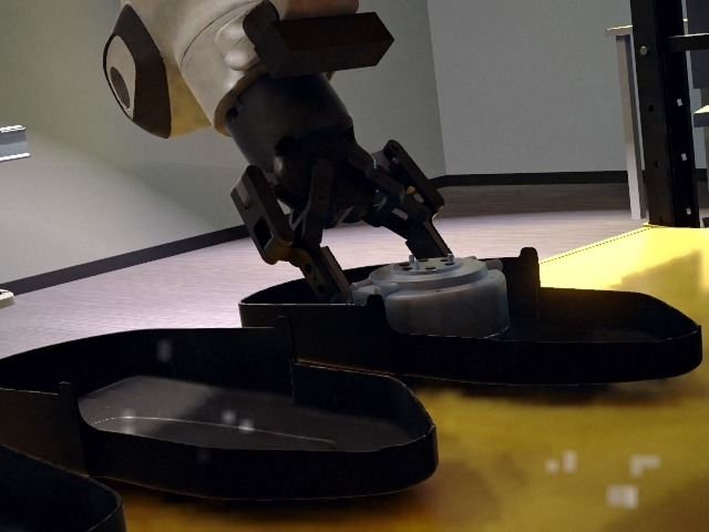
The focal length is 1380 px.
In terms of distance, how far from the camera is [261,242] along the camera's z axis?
852 millimetres

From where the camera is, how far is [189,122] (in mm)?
1006

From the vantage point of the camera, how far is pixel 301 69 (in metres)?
0.863

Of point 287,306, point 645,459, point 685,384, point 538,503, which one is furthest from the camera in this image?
point 287,306

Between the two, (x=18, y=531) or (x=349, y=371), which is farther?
(x=349, y=371)

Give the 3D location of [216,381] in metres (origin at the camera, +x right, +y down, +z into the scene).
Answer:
(-0.080, 0.067, 0.805)

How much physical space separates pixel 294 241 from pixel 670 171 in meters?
0.571

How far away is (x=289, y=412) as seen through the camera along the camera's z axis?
744mm

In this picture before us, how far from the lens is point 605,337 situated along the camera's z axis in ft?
2.712

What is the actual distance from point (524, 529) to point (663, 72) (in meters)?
0.806

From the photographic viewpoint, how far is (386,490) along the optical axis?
1.948 ft

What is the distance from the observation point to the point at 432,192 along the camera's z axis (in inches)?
36.63

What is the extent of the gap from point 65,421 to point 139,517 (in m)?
0.062

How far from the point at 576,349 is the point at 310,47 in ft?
0.858

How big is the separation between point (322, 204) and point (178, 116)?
185 mm

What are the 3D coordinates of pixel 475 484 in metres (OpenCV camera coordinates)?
(0.055, 0.100, 0.629)

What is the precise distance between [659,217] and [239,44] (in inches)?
21.70

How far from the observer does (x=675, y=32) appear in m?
1.273

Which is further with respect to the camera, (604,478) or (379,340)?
(379,340)

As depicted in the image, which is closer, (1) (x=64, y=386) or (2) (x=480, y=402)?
(1) (x=64, y=386)

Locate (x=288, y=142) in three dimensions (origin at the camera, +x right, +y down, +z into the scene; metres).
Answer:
(-0.042, -0.079, 0.888)

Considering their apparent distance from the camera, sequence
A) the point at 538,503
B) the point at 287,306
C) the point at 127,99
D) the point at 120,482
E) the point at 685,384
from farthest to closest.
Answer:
1. the point at 127,99
2. the point at 287,306
3. the point at 685,384
4. the point at 120,482
5. the point at 538,503

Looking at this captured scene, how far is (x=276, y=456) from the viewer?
597 mm
